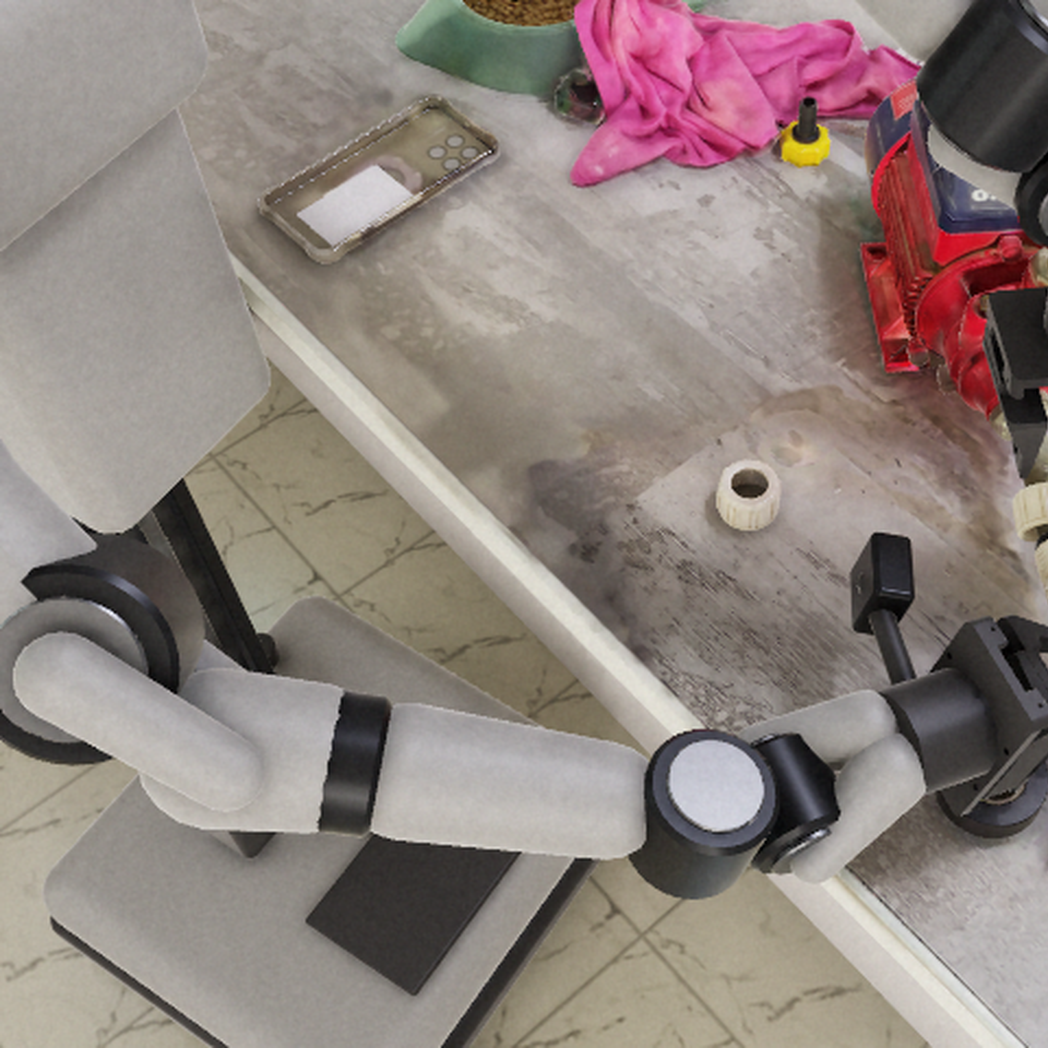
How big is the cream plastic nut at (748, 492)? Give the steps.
True size ≈ 4.3 cm
Edges: (742, 530), (754, 460)
Size in the image = √((754 − 742)² + (530 − 460)²) = 71 px
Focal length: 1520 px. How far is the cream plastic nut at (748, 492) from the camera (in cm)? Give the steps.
Depth = focal length × true size ÷ size in the image = 1520 × 4.3 ÷ 71 = 92.1 cm
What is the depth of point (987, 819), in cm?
81.7
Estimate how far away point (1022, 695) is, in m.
0.732
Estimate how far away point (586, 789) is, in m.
0.680
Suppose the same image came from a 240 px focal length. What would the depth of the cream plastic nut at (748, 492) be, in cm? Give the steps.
Depth = focal length × true size ÷ size in the image = 240 × 4.3 ÷ 71 = 14.5 cm
